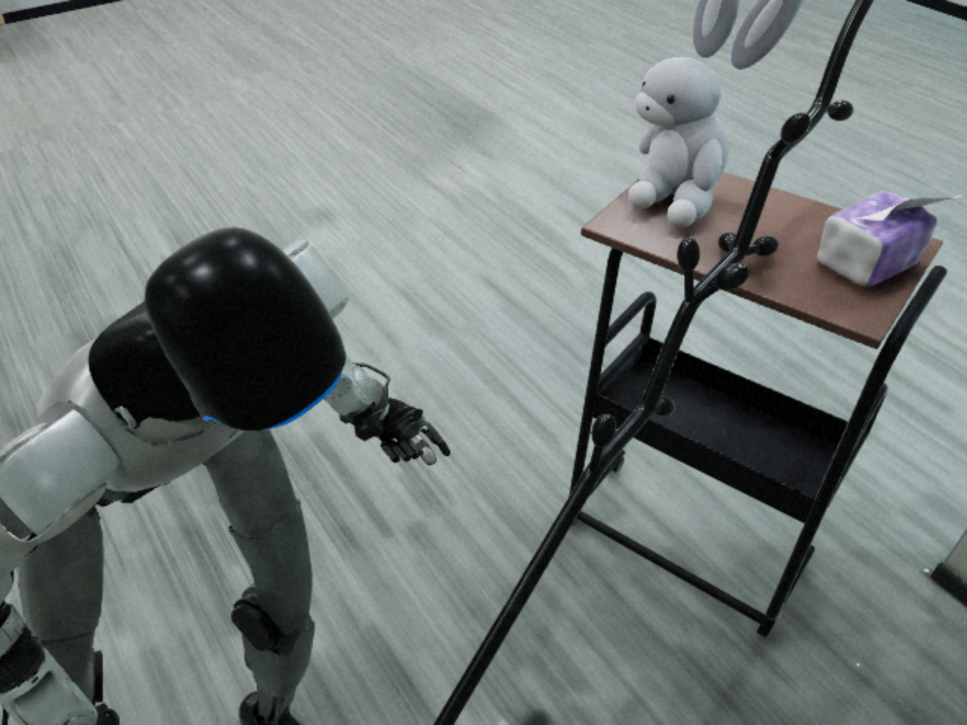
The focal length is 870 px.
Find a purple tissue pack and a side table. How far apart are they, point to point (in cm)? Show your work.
Purple tissue pack: at (884, 249), depth ≈ 116.7 cm
Side table: at (806, 455), depth ≈ 152.5 cm
Offset across the image ≈ 31.9 cm
Depth offset = 152.5 - 116.7 = 35.8 cm
Distance = √(offset across the image² + depth offset²) = √(31.9² + 35.8²) = 48.0 cm
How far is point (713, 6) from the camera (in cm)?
126.0
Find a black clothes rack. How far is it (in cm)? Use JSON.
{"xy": [722, 274], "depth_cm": 110.7}
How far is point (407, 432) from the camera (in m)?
1.189
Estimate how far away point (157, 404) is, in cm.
71.0
